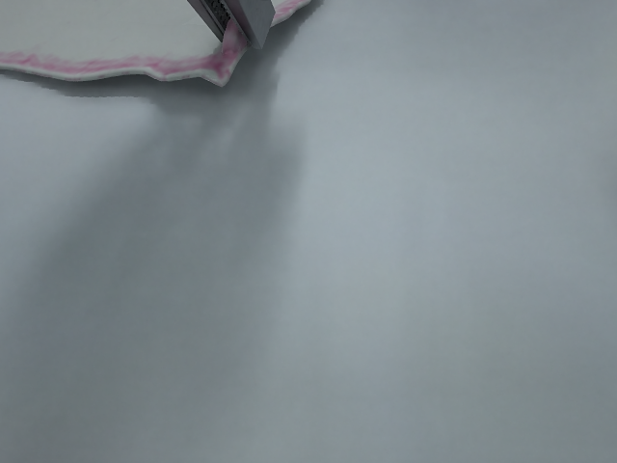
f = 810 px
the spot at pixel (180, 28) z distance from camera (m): 0.46
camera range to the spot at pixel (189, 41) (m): 0.44
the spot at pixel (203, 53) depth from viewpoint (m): 0.43
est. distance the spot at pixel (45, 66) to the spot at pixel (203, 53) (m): 0.10
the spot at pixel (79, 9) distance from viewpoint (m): 0.50
